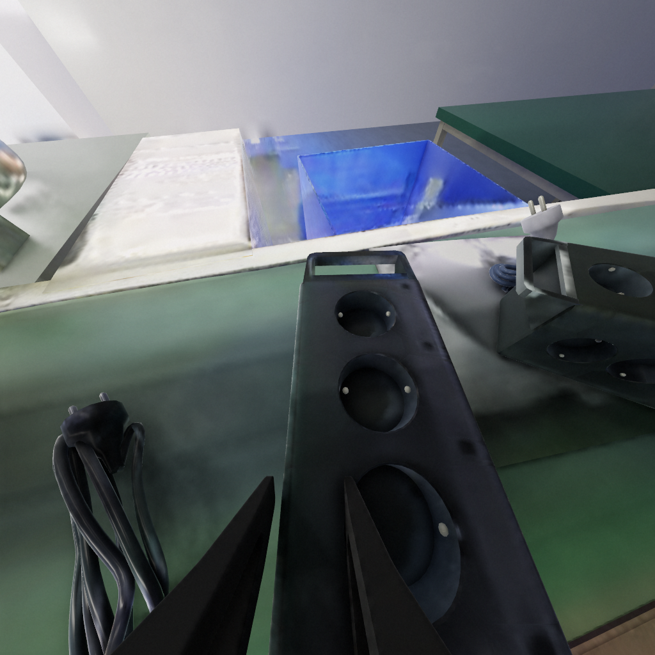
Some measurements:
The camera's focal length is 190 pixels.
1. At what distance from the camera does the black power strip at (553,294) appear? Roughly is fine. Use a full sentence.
In camera coordinates, the black power strip at (553,294) has a depth of 16 cm.
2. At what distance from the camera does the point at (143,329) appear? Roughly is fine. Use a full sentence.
In camera coordinates, the point at (143,329) has a depth of 26 cm.
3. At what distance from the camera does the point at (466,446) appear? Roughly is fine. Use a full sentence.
In camera coordinates, the point at (466,446) has a depth of 8 cm.
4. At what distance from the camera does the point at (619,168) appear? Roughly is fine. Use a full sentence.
In camera coordinates, the point at (619,168) has a depth of 50 cm.
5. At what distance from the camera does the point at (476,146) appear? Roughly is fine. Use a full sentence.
In camera coordinates, the point at (476,146) has a depth of 72 cm.
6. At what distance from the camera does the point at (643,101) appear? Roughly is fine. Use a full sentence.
In camera coordinates, the point at (643,101) has a depth of 82 cm.
